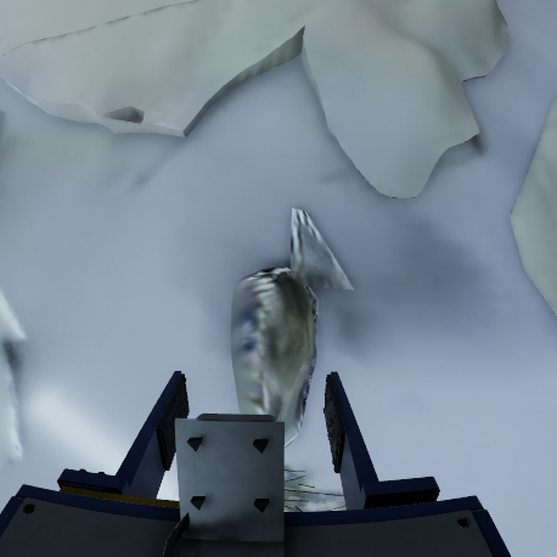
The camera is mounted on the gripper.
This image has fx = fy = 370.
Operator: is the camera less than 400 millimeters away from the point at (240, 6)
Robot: yep
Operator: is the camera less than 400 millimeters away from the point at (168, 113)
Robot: yep
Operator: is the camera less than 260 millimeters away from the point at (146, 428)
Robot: yep
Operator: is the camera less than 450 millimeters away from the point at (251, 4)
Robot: yep
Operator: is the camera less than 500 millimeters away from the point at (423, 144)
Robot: yep
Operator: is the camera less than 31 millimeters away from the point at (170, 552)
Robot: nope
